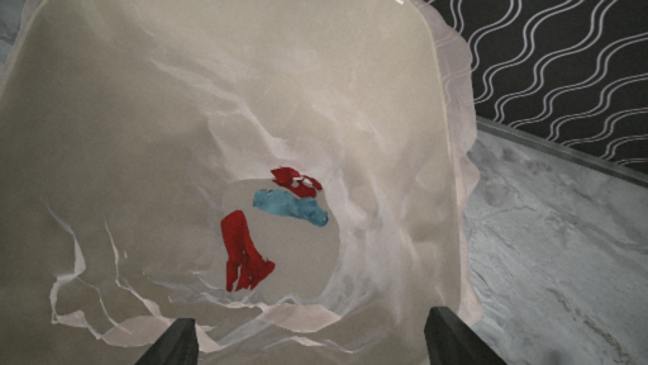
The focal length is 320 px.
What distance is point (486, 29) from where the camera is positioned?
0.354 metres

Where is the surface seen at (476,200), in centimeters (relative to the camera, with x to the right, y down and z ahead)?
(19.9, 2.4, 41.6)

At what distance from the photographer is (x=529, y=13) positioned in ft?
1.055

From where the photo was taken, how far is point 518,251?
399mm

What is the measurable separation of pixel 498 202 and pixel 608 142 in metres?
0.183

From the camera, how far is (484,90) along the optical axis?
0.433 m

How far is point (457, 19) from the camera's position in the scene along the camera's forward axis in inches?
14.00

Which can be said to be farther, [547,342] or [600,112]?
[600,112]

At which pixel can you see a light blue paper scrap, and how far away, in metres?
(281, 204), 0.360 metres

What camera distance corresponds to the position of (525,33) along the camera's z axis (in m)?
0.342

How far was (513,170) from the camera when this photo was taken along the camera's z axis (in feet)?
1.419

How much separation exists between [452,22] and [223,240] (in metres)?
0.355

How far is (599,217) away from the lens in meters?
0.419

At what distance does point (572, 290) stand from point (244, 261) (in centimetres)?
39.6

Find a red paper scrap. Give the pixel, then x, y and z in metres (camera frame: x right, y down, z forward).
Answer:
(281, 179), at (-0.049, -0.004, 0.369)

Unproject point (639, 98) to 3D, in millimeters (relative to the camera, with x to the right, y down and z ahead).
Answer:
(358, -95, 362)

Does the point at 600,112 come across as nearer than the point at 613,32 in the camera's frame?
No

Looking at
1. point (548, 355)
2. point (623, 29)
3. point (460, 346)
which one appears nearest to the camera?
point (460, 346)

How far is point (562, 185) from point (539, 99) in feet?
0.395
